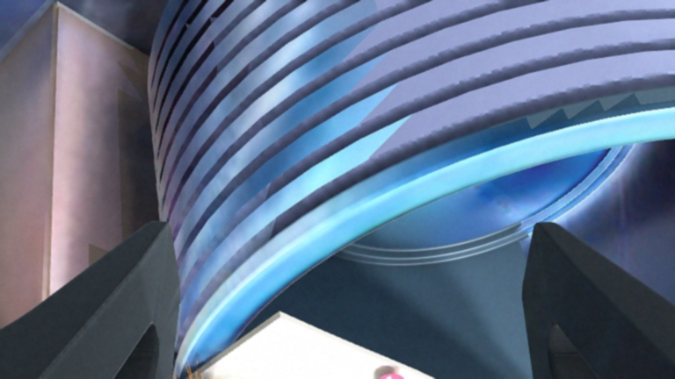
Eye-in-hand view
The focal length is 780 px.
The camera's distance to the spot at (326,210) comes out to 39.2 cm.
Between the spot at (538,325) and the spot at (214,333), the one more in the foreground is the spot at (538,325).
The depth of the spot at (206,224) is 47.1 cm.
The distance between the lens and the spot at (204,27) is 55.7 cm.
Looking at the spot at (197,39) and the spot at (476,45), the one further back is the spot at (197,39).
